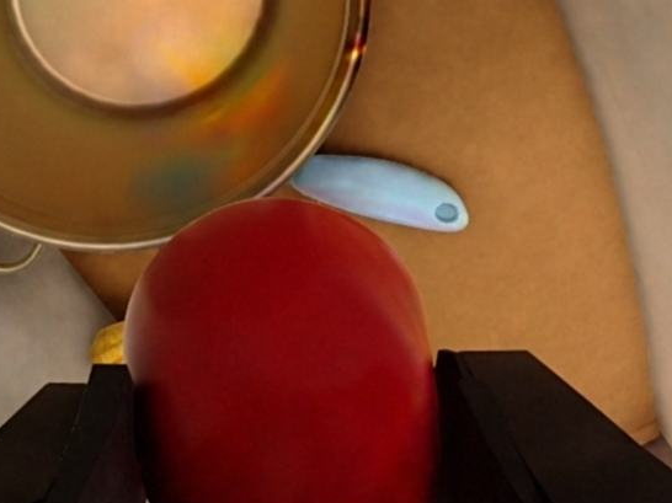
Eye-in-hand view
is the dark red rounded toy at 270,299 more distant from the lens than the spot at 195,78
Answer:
no
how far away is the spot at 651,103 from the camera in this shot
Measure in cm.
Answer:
12.6 centimetres
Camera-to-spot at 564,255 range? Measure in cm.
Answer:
18.0 centimetres
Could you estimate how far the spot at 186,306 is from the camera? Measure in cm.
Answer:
7.0 centimetres
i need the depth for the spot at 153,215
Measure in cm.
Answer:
12.4 centimetres
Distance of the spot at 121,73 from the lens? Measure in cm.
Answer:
14.5 centimetres
